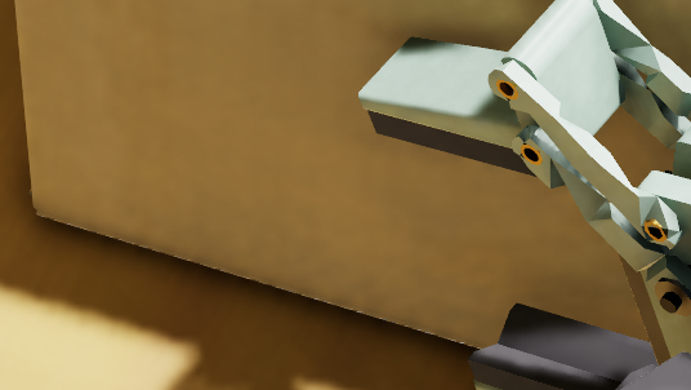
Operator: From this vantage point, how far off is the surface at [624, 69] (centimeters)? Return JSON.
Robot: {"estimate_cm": 90.8}
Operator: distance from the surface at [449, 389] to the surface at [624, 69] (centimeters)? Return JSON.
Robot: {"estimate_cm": 15.3}
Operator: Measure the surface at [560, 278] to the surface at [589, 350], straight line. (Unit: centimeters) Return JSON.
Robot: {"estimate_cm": 2.9}
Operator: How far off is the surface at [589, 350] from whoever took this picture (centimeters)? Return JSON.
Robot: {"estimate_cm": 98.1}
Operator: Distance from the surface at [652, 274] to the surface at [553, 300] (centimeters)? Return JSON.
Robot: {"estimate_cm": 11.2}
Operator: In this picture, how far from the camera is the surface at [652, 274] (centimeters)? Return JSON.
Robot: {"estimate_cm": 90.1}
